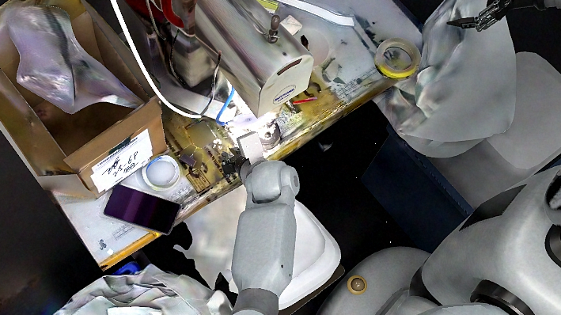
will need to grip the tape roll near x=161, y=187, how wide is it
(in m) Digits only.
0.09

Give me the width of the black smartphone near x=155, y=219, please. (in m) Digits only.
0.08

Give me the longest visible dimension of the black smartphone near x=155, y=219. (in m) Digits only.
0.17

